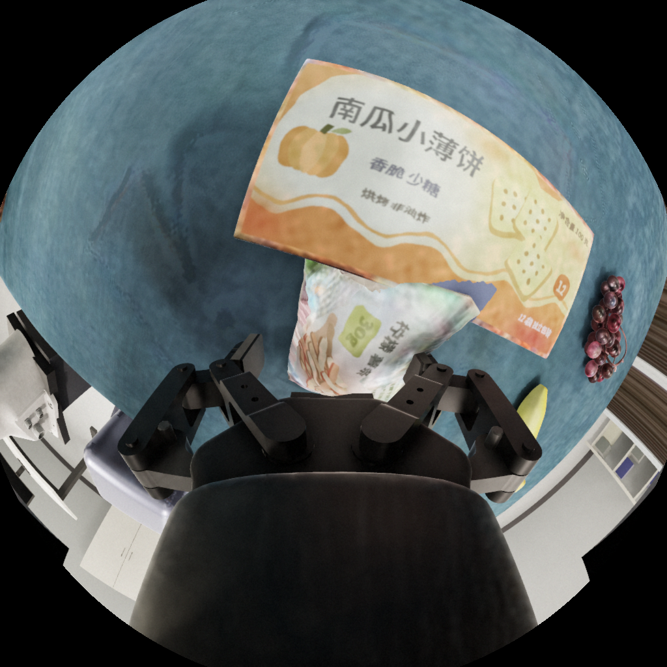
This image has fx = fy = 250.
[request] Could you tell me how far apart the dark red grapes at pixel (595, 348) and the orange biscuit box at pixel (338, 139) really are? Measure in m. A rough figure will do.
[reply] 0.28 m.
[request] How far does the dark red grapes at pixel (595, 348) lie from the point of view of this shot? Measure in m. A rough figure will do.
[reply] 0.14 m.
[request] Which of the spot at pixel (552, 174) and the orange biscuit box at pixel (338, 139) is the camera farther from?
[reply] The spot at pixel (552, 174).
